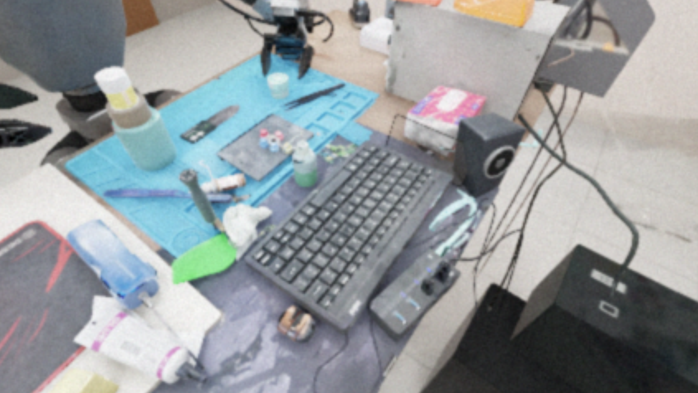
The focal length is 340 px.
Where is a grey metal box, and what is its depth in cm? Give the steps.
Location: (492, 55)
Edges: (392, 23), (542, 70)
Size in the image = √((542 - 392)² + (70 - 23)²) = 157 px
Physical size ≈ 23.3 cm
Distance = focal length × physical size / size in the image = 340 × 23.3 / 157 = 50.5 cm
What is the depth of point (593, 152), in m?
1.63
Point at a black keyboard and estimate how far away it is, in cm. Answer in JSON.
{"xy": [335, 251], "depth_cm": 40.1}
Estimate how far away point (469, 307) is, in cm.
113.5
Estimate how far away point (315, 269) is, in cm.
38.6
